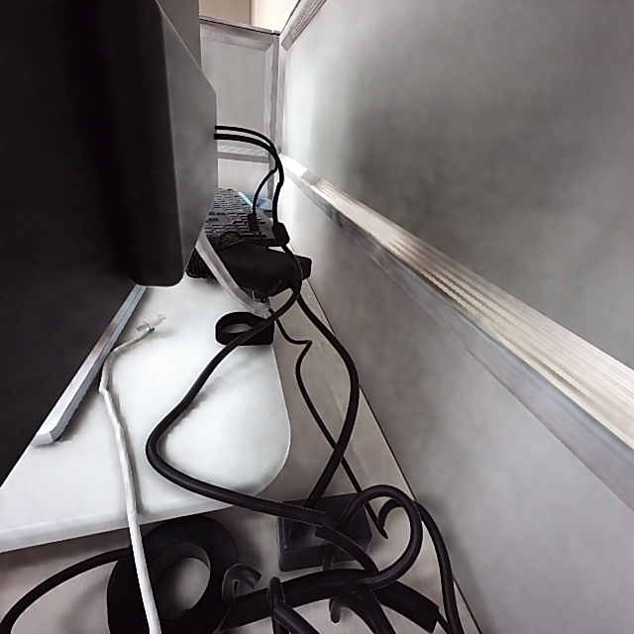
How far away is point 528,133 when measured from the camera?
15.5 cm

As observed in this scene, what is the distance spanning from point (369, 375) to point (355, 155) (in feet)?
0.851

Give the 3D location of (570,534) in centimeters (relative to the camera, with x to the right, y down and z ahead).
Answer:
(10.1, 8.7, 12.5)

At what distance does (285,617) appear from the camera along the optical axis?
4.61 inches

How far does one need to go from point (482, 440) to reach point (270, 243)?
39.5 centimetres

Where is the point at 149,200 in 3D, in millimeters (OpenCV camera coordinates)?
(-73, -51, 136)

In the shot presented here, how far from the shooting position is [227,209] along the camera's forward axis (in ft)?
1.976

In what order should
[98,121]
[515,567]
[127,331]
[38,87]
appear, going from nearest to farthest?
[38,87]
[98,121]
[515,567]
[127,331]

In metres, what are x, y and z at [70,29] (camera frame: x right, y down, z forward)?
(-0.081, -0.095, 0.103)

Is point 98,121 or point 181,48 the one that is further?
point 181,48

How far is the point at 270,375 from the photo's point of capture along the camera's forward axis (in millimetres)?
242

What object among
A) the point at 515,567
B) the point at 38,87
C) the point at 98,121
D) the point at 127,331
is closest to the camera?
the point at 38,87

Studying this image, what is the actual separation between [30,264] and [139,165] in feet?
0.220

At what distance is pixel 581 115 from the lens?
131 mm

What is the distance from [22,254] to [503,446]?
0.201 metres

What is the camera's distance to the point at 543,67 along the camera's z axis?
0.147 m

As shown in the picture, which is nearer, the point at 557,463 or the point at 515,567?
the point at 557,463

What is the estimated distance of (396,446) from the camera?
26.0 cm

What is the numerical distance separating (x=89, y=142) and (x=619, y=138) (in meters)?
0.199

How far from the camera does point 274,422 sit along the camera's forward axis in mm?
203

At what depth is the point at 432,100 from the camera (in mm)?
228

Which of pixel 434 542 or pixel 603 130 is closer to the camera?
pixel 603 130

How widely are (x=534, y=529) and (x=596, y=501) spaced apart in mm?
37
